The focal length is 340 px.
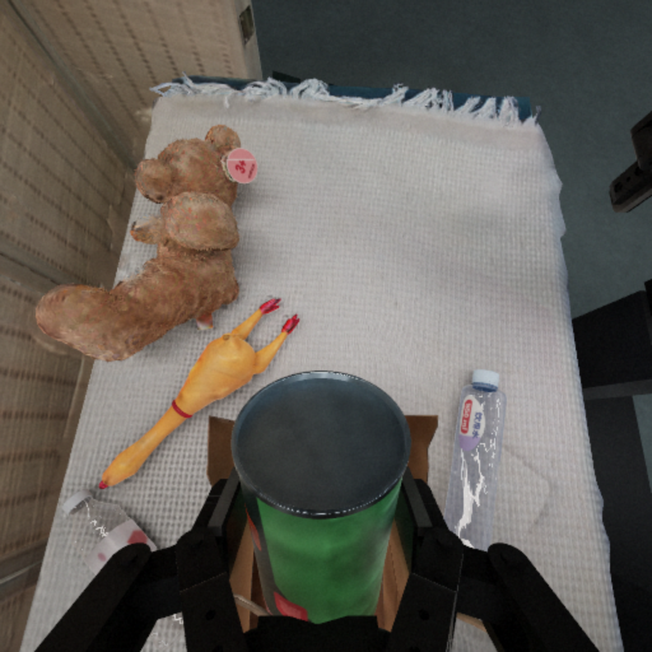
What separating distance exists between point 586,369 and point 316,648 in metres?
0.748

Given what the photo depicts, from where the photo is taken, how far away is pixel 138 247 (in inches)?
21.70

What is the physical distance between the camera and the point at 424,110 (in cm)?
63.9

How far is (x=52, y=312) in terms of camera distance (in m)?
0.339

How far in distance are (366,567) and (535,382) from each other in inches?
18.33

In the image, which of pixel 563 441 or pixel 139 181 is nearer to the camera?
pixel 139 181

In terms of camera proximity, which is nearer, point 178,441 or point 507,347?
point 178,441

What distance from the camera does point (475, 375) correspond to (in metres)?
0.464

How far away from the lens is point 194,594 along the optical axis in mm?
87

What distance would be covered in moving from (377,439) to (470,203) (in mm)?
569

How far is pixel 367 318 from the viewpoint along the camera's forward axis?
1.706 feet

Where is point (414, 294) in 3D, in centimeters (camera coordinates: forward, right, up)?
(53.2, 14.0, 4.9)

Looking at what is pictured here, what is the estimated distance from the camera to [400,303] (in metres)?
0.528

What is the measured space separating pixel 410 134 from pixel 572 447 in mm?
576

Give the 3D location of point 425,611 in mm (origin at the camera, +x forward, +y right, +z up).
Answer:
(83, 25, -71)

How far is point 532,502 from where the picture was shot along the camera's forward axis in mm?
449
